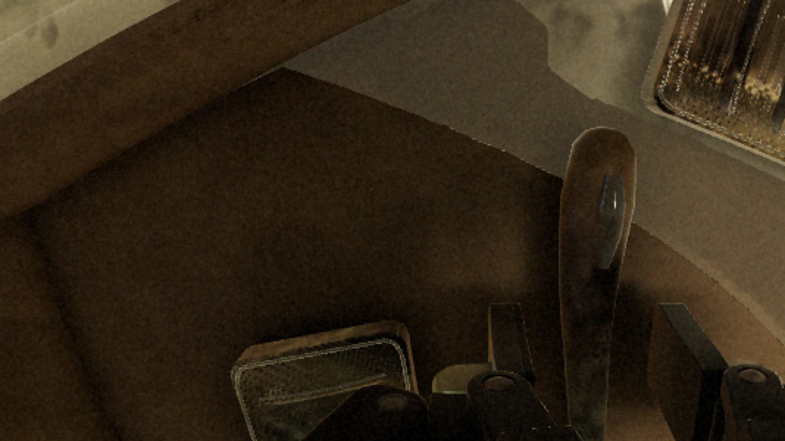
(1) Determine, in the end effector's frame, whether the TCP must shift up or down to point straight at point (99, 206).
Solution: up
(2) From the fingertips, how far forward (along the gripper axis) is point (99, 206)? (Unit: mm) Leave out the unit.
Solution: 17
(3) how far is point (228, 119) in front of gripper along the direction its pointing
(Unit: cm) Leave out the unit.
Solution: 1.9
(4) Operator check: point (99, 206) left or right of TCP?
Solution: left
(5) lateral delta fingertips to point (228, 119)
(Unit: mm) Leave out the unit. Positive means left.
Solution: +86
